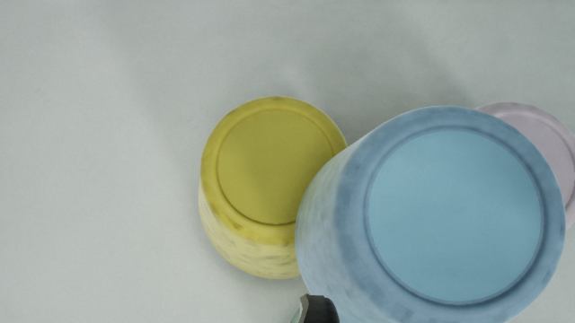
<question>Depth ordering question: the spot at column 108, row 320 in front of the spot at column 554, row 140 relative to the camera?
A. No
B. Yes</question>
<answer>A. No</answer>
<question>How far off is the spot at column 495, row 311 from the spot at column 323, row 144?
A. 16 centimeters
B. 11 centimeters</question>
<answer>B. 11 centimeters</answer>
<question>How much further from the lens than the spot at column 495, row 311 is the spot at column 8, row 228?
A. 10 centimeters
B. 17 centimeters
C. 31 centimeters</question>
<answer>B. 17 centimeters</answer>
<question>Estimate how far from the lens the spot at column 144, row 254 is.
A. 31 centimeters
B. 15 centimeters</question>
<answer>A. 31 centimeters</answer>
<question>farther from camera: the spot at column 323, row 144 than the spot at column 61, row 240?
A. No
B. Yes</question>
<answer>A. No</answer>
